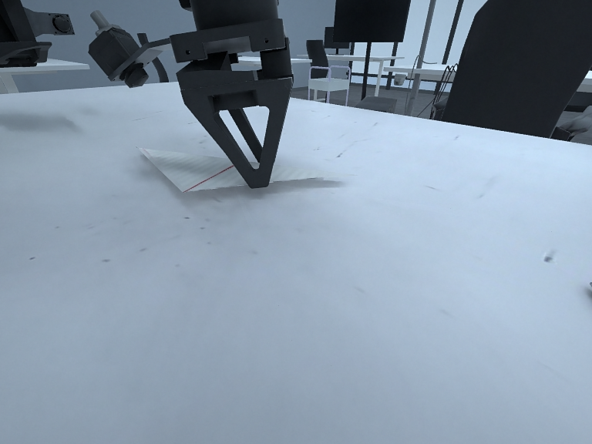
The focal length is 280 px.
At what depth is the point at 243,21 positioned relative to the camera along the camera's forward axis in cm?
16.6

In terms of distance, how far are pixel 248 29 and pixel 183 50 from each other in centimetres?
3.9

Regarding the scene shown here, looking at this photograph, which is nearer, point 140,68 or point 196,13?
point 196,13

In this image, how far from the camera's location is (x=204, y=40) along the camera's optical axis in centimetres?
15.1

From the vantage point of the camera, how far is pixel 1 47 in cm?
30.0

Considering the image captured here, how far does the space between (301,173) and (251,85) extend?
0.10 m

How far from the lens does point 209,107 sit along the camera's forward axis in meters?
0.17

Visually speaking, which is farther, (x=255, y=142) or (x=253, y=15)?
(x=255, y=142)

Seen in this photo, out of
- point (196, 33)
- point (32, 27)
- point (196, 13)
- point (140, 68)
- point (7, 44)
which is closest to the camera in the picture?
point (196, 33)

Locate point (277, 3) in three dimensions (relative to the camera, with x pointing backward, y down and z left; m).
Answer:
(-0.207, -0.165, 0.015)

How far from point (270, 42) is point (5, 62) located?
0.39 metres

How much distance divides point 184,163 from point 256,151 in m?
0.07

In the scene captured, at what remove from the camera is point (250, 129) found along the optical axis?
252mm

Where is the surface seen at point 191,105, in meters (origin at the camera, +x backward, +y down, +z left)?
(-0.167, -0.072, 0.065)

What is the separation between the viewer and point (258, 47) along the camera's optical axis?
15.3 centimetres

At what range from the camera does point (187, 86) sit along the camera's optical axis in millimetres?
161

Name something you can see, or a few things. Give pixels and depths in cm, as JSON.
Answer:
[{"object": "white lined paper", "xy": [196, 173], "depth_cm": 23.4}]

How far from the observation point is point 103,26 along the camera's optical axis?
184mm
